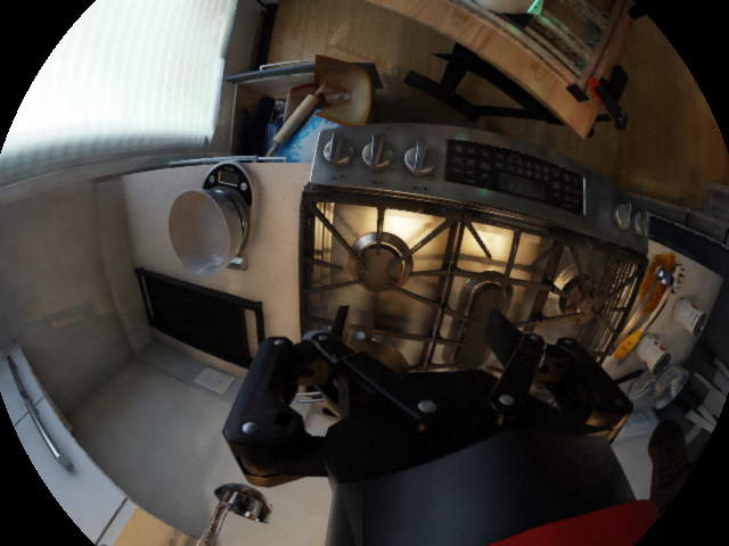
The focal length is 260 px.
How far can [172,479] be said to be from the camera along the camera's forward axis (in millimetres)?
379

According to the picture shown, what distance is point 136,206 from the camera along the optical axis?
57.2 centimetres

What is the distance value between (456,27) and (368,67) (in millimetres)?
589

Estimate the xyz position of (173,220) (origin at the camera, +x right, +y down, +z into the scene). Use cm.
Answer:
(-40.1, -11.1, 44.7)

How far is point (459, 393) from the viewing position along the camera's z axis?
80mm

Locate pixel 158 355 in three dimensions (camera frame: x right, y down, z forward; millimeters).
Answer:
(-751, 302, 727)

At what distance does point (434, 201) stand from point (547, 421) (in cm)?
41.0

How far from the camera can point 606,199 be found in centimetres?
36.4

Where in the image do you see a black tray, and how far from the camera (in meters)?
(211, 317), 0.636 meters

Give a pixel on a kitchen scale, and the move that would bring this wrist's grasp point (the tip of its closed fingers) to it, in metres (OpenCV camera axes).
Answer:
[205,241], offset (-0.388, -0.096, 0.345)

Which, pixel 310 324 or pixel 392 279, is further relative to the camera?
pixel 310 324

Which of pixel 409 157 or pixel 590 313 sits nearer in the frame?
pixel 409 157

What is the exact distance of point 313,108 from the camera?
39.82 inches

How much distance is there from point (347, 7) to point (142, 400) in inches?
78.93

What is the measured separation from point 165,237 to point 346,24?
1385mm

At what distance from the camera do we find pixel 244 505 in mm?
208

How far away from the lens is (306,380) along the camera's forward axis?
0.107m

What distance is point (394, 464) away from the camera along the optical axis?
0.177 feet

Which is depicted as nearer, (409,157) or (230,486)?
(230,486)
